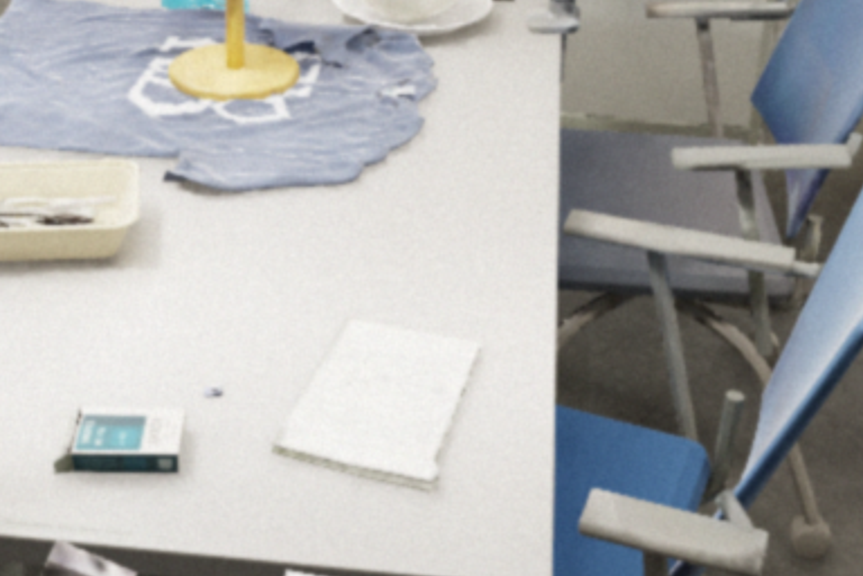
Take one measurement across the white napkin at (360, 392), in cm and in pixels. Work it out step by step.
True span ≈ 13.8 cm
Endpoints: (308, 378), (453, 419)
Apparent span = √((453 − 308)² + (419 − 378)²) = 151 px
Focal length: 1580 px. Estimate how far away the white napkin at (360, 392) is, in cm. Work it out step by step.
Distance from the camera = focal length × true span / apparent span = 1580 × 13.8 / 151 = 144.4 cm
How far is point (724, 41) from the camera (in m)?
3.227
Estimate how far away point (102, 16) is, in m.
2.160
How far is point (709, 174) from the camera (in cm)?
247.0
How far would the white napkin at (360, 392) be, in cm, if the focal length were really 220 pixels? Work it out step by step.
Distance from the camera = focal length × true span / apparent span = 220 × 13.8 / 151 = 20.1 cm
